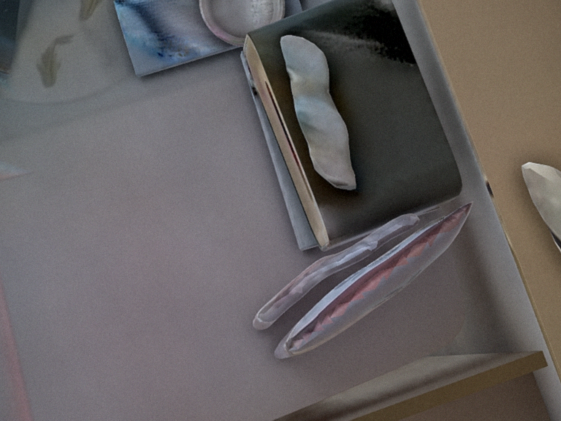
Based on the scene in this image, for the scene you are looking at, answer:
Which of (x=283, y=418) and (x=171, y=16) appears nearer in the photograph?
(x=171, y=16)

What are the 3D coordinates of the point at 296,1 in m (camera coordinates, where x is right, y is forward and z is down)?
(0.014, 1.667, -0.185)

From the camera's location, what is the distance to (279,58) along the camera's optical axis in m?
1.524

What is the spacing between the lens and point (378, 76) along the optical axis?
1.528 meters

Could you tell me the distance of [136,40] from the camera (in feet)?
5.432

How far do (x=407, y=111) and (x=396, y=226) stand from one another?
3.90 inches

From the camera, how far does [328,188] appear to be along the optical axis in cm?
151.7

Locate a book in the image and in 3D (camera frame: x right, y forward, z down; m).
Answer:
(294, 207), at (0.012, 1.643, -0.003)

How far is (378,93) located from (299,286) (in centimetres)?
16.8

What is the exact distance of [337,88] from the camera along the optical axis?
152.5cm

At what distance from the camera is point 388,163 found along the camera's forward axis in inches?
59.93

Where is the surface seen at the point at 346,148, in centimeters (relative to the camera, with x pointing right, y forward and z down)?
(5.3, 150.2, -5.0)

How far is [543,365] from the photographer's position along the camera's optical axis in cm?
156.6

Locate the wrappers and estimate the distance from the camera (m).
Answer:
(329, 126), 1.495 m

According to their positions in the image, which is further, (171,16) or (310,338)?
(171,16)

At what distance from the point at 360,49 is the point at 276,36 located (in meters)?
0.069

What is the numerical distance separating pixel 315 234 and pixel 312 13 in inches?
7.97

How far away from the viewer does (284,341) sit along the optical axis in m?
1.577

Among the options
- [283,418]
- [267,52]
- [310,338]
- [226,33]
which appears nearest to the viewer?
[310,338]
